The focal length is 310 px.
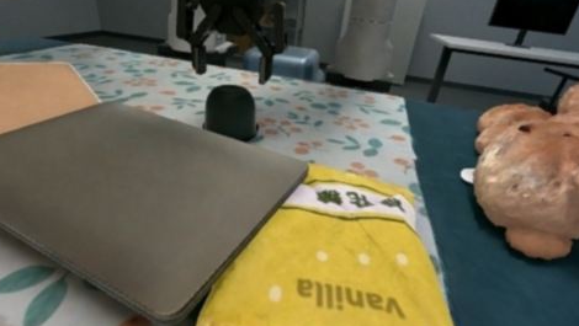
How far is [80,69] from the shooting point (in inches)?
27.04

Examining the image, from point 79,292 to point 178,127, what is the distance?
202 millimetres

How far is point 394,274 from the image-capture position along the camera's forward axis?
23.0cm

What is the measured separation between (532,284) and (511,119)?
1.158 feet

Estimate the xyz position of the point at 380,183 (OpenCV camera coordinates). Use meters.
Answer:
(0.105, 0.024, 0.350)

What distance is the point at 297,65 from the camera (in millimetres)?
934

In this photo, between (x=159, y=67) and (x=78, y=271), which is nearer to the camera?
(x=78, y=271)

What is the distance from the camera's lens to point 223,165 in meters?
0.31

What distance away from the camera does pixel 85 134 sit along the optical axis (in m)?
0.34

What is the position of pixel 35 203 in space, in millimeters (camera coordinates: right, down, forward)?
(-196, 31, 243)

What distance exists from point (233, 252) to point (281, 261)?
39 millimetres

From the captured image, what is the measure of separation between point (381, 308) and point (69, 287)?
0.22m

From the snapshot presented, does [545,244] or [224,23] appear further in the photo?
[224,23]

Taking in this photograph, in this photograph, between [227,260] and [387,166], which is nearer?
[227,260]

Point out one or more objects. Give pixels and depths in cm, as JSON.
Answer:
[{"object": "grey laptop", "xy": [157, 247], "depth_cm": 21.5}, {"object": "black cup", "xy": [228, 111], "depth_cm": 42.2}]

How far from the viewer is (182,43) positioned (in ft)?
2.82

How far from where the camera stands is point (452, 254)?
11.65 inches

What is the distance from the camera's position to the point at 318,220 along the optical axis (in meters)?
0.27
